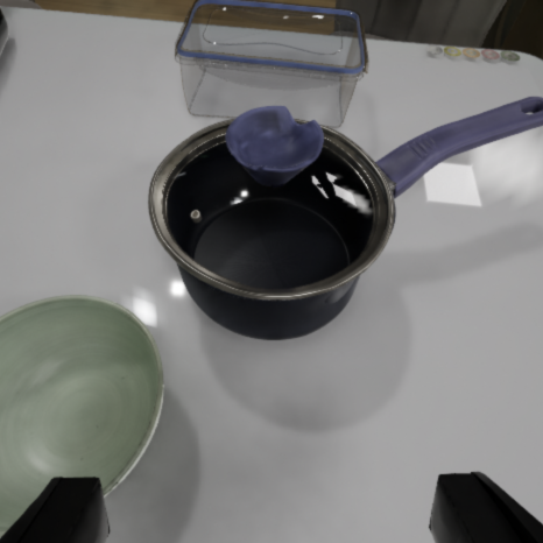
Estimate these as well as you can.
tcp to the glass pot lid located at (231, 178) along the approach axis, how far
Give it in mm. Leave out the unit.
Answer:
162
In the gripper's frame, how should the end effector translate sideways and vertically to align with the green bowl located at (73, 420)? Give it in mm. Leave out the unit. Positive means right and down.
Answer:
(-138, 74)
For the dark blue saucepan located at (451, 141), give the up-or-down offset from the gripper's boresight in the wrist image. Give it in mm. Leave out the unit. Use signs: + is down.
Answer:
-112
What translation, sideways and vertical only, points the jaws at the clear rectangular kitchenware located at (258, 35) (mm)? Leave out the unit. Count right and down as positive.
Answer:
(-20, -230)
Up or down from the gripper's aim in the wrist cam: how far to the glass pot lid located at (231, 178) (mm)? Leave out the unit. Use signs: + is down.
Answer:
-85
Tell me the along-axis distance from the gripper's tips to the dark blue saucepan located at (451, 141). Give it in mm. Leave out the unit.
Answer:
214
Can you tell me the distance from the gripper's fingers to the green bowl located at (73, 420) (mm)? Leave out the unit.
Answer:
205
